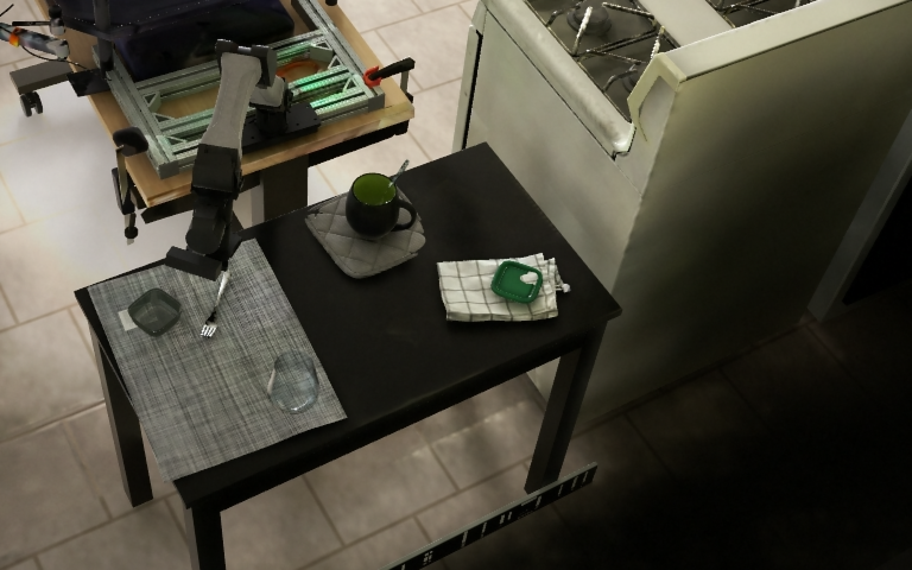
Estimate the glass's real width, not how big it looks in the image. I need it in feet. Answer in JSON.
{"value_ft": 0.3}
Distance, the white checked towel near (474,285) to the glass near (289,382), in feet? Answer in JSON.
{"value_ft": 1.5}
